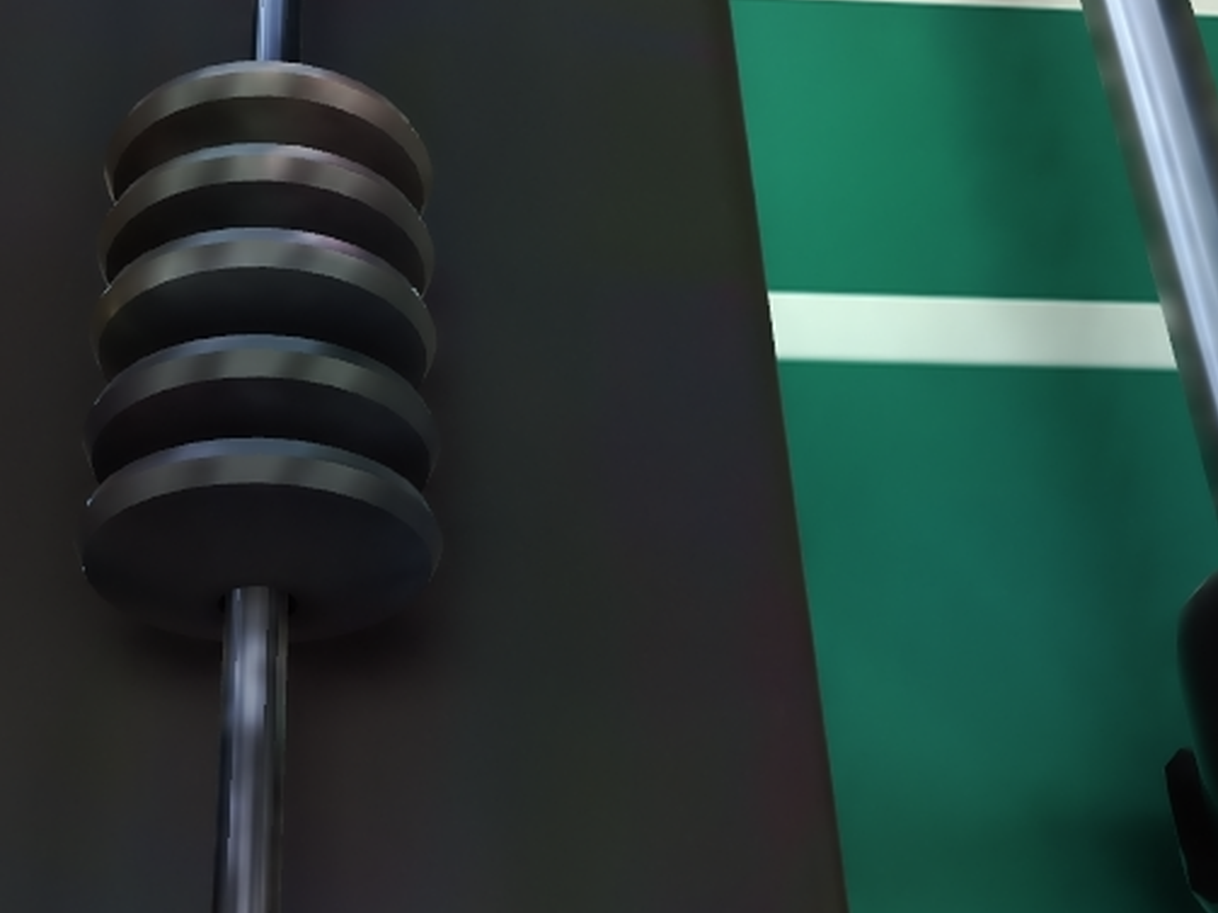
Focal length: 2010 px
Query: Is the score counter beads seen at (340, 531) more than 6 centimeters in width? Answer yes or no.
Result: No
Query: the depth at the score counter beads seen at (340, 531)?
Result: 17.4 centimeters
